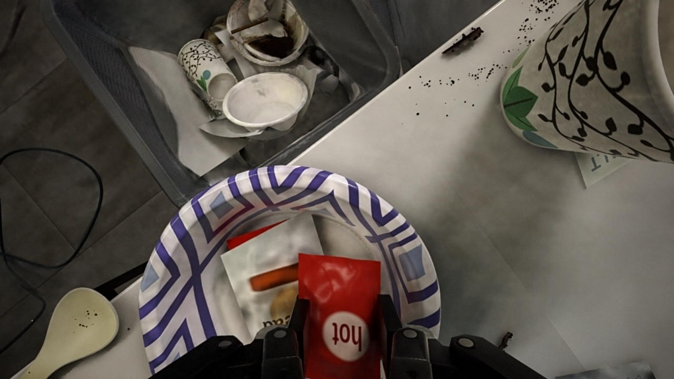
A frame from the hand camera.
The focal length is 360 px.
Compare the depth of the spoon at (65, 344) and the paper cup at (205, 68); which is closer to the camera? I'd say the spoon.
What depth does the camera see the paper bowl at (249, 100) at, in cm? 70.1 centimetres from the camera.
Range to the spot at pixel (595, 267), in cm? Depth: 21.0 centimetres.
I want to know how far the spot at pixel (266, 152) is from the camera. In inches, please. 32.0 inches from the camera.
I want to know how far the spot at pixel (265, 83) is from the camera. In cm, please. Around 70.2 centimetres.
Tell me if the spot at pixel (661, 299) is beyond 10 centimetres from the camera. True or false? True.
